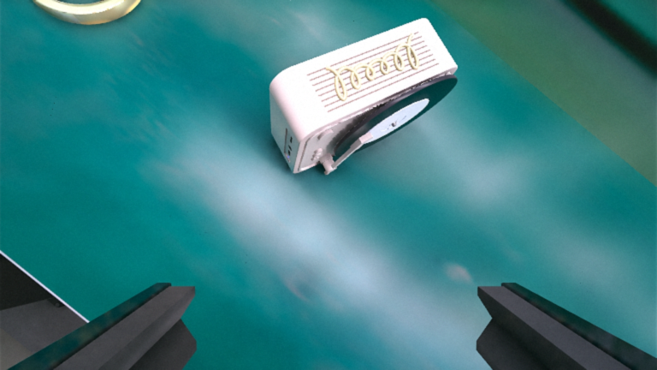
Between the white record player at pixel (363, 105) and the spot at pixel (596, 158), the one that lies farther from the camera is the spot at pixel (596, 158).
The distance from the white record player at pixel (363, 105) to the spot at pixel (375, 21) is 191 mm.
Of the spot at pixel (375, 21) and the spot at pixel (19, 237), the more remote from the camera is the spot at pixel (375, 21).
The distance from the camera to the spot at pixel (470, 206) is 273 mm.
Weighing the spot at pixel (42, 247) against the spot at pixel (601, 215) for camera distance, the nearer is the spot at pixel (42, 247).
